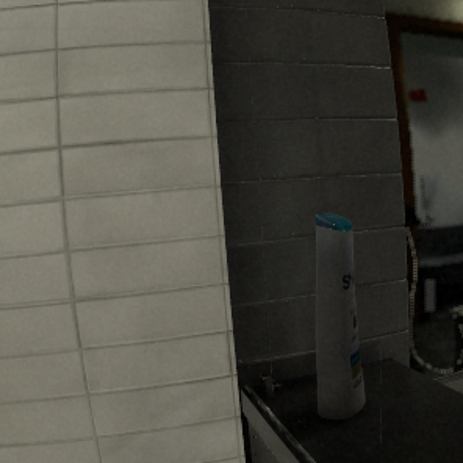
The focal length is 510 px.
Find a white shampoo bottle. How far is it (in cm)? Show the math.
Location: (348, 371)
Endpoints: (334, 214), (342, 418)
Span in the image = √((342 − 334)² + (418 − 214)²) = 204 px
Real span ≈ 21.4 cm
Distance = focal length × real span ÷ span in the image = 510 × 21.4 ÷ 204 = 53.5 cm
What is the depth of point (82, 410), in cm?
71.6
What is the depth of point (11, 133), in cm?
67.1
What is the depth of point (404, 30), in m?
1.902
